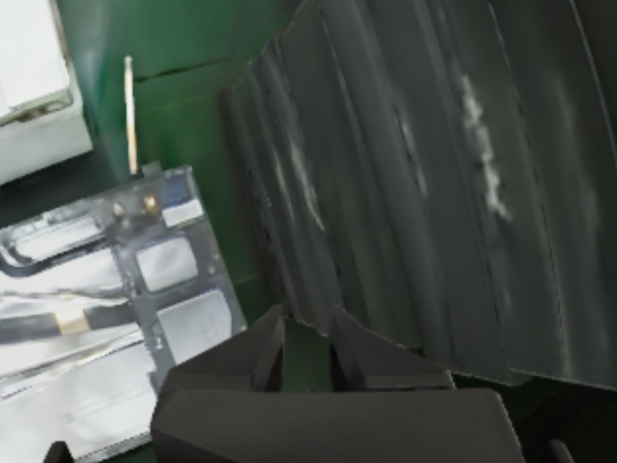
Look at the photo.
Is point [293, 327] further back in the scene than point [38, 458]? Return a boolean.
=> True
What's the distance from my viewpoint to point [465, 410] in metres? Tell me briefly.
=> Looks like 0.091 metres.
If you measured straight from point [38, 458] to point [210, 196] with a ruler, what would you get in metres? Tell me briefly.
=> 0.205 metres
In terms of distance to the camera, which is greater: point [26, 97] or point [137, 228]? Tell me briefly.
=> Point [137, 228] is deeper.
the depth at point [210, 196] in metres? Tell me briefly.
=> Looks like 0.347 metres.
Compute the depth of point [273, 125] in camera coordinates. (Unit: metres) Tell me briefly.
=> The depth is 0.265 metres.
